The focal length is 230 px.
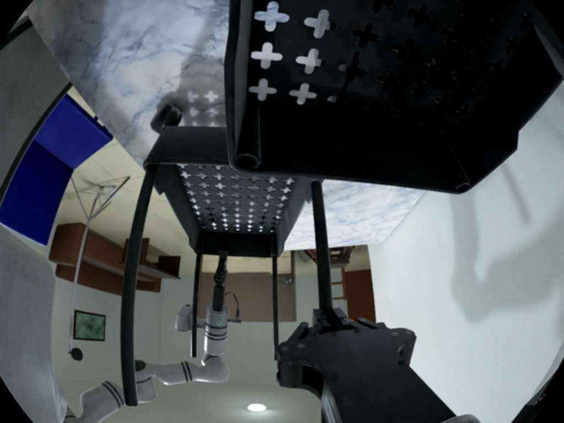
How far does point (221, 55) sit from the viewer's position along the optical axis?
206 mm

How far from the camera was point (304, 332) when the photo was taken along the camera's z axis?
0.475 feet

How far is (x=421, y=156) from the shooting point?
161mm

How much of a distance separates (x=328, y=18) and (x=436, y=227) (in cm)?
52.0

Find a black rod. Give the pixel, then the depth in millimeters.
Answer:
(317, 189), 224 millimeters

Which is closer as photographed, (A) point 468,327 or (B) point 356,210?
(A) point 468,327

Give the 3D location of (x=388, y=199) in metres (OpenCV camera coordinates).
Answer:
(0.263, -0.031, 0.513)

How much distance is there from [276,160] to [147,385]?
1.954 feet

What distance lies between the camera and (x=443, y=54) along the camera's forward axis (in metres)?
0.10

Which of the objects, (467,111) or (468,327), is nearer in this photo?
(467,111)

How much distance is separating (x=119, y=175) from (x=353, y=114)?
1955 millimetres

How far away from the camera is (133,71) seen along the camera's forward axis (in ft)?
0.66

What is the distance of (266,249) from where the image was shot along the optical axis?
535 mm

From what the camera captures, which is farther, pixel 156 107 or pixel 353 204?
pixel 353 204

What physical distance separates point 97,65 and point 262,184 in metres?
0.31

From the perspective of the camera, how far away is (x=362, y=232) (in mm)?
710

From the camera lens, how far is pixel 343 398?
0.07 metres

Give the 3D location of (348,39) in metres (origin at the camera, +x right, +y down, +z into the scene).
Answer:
(0.039, -0.100, 0.100)
